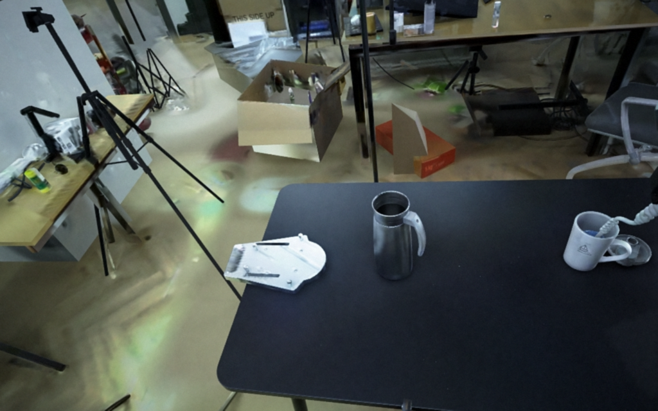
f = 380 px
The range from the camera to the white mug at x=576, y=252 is 89.6 cm.
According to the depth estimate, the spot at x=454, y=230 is 106.8 cm from the camera.
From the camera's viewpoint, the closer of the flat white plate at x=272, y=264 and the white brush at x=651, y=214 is the white brush.
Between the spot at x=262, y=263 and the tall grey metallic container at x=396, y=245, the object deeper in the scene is the spot at x=262, y=263.
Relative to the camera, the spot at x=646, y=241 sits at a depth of 95.4 cm.
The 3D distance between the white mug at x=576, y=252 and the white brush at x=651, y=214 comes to 23.1 cm.
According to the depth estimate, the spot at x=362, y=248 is 106.9 cm from the camera.
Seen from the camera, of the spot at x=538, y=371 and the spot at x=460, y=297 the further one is the spot at x=460, y=297.
